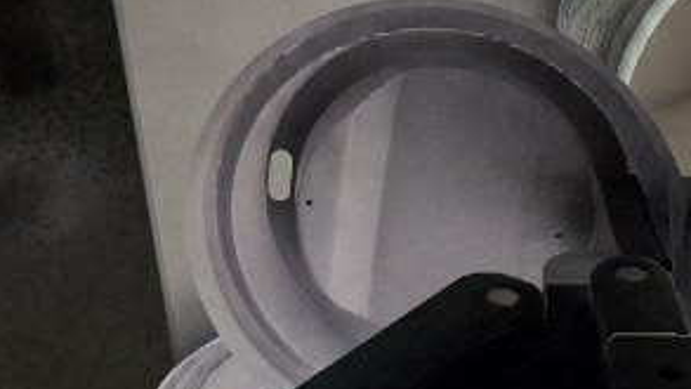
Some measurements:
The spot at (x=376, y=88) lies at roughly 16.8 centimeters from the camera.
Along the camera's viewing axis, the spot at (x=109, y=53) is 121.0 centimeters out.
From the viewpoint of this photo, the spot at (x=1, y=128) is 124.9 centimeters away.
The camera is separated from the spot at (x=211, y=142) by 16.9 centimeters.
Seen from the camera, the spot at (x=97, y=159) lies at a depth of 126.2 centimeters.
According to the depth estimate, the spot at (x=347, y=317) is 19.7 centimeters from the camera.
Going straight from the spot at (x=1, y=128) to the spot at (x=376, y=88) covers 117.1 centimeters.
